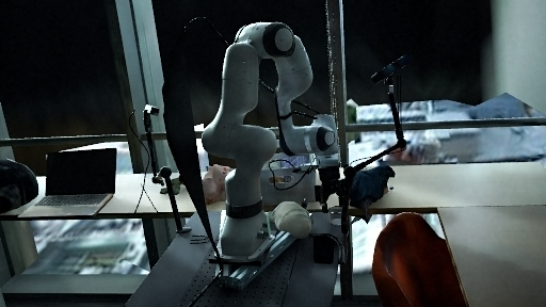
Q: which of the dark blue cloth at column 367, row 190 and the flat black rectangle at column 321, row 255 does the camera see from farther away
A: dark blue cloth
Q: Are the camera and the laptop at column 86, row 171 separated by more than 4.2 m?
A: No
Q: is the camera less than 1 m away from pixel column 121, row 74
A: No
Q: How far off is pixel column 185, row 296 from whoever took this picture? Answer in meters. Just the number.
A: 1.64
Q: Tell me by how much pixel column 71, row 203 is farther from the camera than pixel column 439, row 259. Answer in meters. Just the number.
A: 0.36
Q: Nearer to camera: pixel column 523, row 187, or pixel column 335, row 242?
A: pixel column 335, row 242
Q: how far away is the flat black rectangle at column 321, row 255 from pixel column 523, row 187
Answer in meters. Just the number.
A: 0.96
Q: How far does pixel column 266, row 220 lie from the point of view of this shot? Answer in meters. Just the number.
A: 1.79
